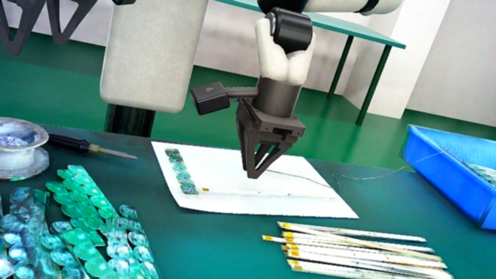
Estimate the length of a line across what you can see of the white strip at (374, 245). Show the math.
Actual size ≈ 23.6 cm
Endpoints: (280, 225), (441, 259)
Size in pixels = √((441 − 280)² + (259 − 225)²) = 165 px
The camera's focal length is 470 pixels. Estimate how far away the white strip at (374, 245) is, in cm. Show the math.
Depth = focal length × actual size ÷ size in pixels = 470 × 23.6 ÷ 165 = 67.2 cm
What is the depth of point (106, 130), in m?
1.080
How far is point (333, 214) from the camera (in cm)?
70.5
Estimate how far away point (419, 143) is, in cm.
98.8
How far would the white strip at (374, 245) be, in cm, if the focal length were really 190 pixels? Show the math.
Depth = focal length × actual size ÷ size in pixels = 190 × 23.6 ÷ 165 = 27.2 cm
